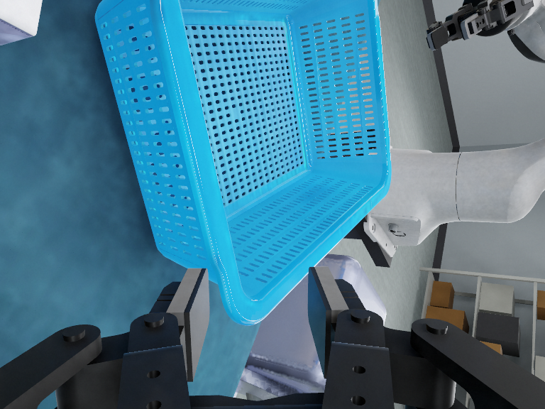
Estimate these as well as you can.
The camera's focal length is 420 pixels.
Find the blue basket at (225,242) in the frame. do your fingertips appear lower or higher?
Lower.
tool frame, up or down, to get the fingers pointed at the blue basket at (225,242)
Down.
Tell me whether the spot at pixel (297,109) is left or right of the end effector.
Right.
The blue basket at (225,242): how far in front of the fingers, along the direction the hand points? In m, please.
~0.111 m.
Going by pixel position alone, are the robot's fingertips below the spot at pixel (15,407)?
No.
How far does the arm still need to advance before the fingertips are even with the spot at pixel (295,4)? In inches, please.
~14.6 in.
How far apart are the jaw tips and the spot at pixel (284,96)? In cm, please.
~39.2 cm.
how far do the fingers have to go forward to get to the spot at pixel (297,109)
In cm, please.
~40.7 cm.
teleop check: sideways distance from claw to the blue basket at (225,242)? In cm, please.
2.1 cm to the left.
